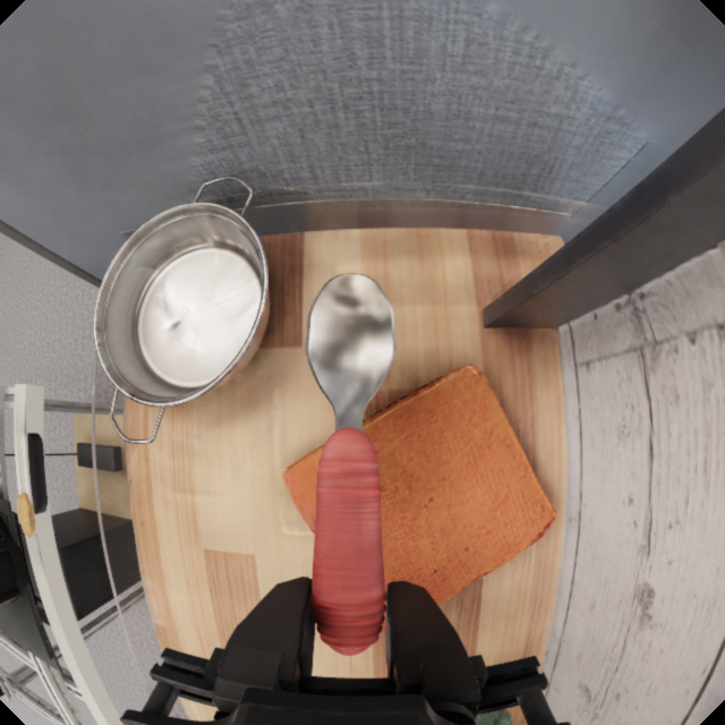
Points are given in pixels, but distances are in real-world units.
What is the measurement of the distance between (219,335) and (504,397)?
15.3 cm

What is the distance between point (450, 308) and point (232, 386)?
0.394 ft

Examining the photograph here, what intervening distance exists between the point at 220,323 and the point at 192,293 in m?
0.03

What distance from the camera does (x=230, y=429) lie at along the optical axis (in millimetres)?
164

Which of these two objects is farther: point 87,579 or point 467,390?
point 87,579

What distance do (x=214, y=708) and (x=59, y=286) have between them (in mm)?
1268

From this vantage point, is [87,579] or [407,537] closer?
[407,537]

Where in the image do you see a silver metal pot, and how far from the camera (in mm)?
[169, 316], 172 mm

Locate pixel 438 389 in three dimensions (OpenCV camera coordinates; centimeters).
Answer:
(3.6, 1.2, 15.6)

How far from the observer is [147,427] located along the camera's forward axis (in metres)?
0.16

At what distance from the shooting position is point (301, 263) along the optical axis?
17.8 cm

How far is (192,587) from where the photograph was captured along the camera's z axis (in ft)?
0.49

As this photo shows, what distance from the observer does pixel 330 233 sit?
180mm

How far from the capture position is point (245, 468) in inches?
6.34

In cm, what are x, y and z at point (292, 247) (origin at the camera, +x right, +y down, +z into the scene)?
(-3.9, -6.4, 17.9)

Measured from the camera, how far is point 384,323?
0.12 meters

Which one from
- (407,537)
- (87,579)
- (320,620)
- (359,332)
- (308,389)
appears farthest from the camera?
(87,579)

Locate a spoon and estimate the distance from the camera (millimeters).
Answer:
(352, 477), 98 millimeters

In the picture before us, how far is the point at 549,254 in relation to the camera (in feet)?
0.59
